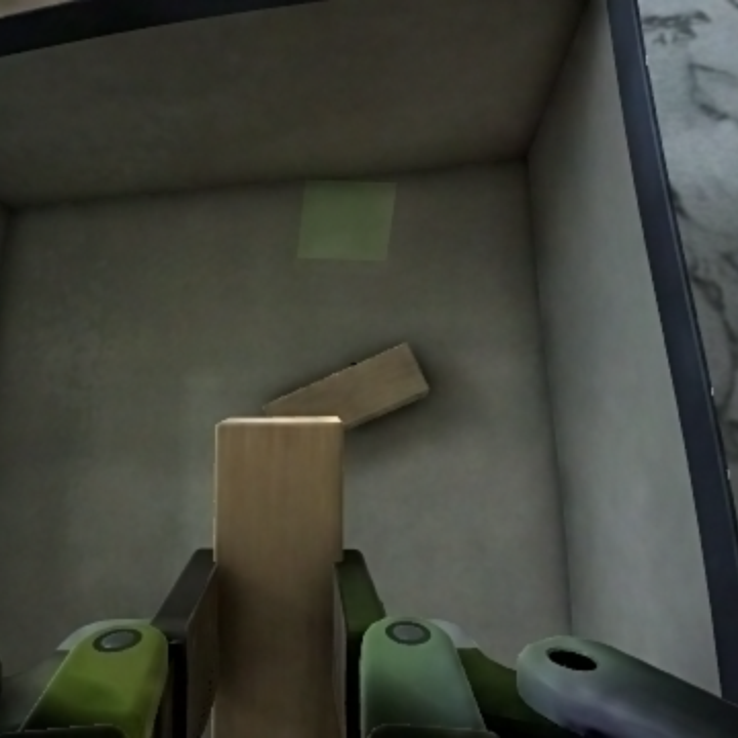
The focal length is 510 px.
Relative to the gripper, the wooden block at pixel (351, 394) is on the right.
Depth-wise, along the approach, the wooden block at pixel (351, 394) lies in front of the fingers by 12.9 cm.
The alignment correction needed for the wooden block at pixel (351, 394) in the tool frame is 2.8 cm right and 3.8 cm up.
